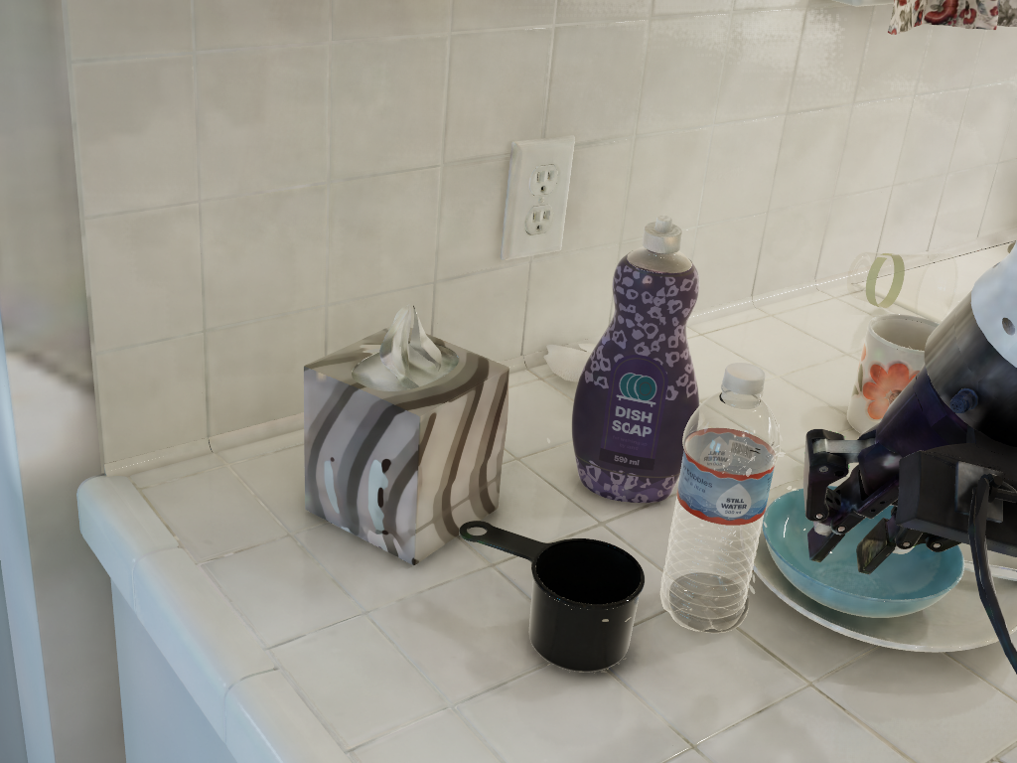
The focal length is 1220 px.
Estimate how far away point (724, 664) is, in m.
0.846
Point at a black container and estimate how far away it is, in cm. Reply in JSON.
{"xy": [591, 584], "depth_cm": 87.2}
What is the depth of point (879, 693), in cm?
83.2
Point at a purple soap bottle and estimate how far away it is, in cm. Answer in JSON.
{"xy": [639, 382], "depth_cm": 97.1}
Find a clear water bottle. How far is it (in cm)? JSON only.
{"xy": [707, 521], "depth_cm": 82.5}
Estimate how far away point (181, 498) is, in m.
0.970
